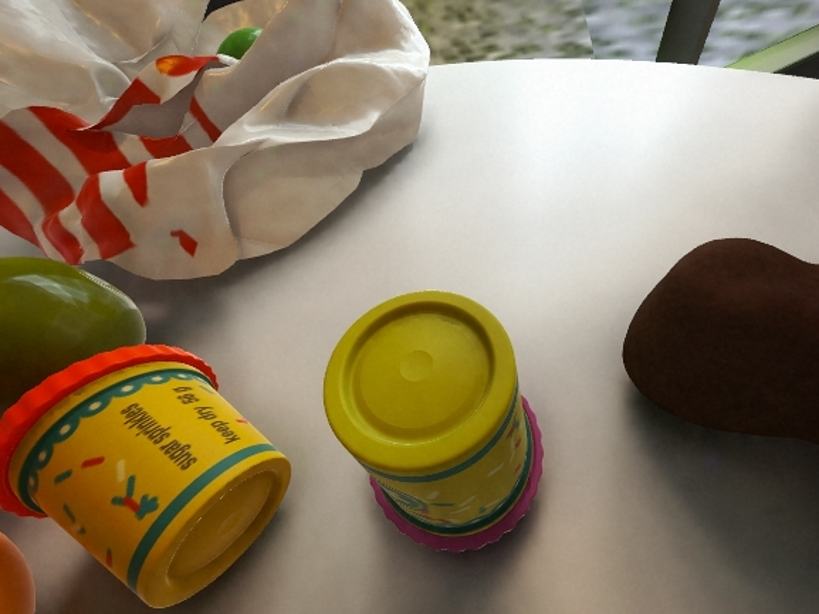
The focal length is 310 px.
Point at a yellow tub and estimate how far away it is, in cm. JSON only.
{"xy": [111, 470], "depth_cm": 7.2}
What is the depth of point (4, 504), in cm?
7.7
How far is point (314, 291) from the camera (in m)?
0.160
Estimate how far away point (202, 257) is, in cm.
16.5
